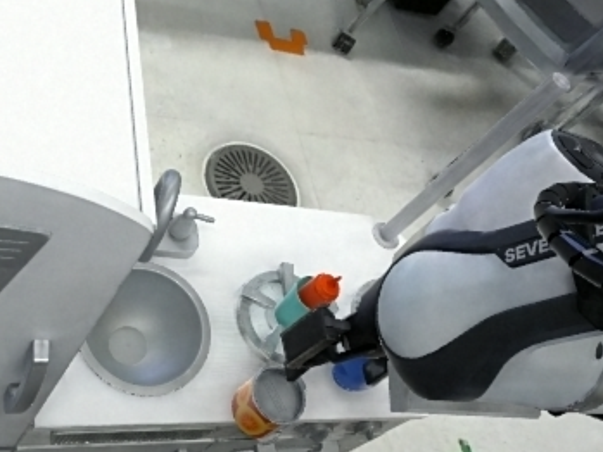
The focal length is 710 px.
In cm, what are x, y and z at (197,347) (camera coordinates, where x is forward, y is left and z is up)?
(83.7, 12.4, -14.3)

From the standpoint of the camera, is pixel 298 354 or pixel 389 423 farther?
pixel 389 423

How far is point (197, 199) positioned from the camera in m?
0.944

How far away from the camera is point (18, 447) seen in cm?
76.9

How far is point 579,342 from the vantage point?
42.2cm

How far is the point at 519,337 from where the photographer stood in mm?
370

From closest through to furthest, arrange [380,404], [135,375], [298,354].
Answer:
[298,354]
[135,375]
[380,404]

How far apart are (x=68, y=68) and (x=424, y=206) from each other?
633 millimetres

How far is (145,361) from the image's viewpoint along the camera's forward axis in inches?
33.71

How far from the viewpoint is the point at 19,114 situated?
421 millimetres

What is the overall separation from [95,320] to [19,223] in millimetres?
147

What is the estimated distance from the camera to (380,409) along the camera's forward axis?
917 millimetres

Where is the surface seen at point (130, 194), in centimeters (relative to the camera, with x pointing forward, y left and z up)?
(43.2, 10.6, 2.0)

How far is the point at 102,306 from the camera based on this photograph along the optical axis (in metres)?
0.490

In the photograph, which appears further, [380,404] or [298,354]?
[380,404]

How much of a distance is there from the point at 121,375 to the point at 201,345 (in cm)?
9.9

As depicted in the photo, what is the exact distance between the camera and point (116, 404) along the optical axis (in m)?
0.751

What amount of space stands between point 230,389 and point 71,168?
468 mm

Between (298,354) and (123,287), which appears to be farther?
(123,287)

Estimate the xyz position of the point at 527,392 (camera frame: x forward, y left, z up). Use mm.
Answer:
(424, -127, -94)

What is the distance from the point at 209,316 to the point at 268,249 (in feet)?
0.465

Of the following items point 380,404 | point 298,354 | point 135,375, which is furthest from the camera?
point 380,404

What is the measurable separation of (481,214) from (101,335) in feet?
1.689
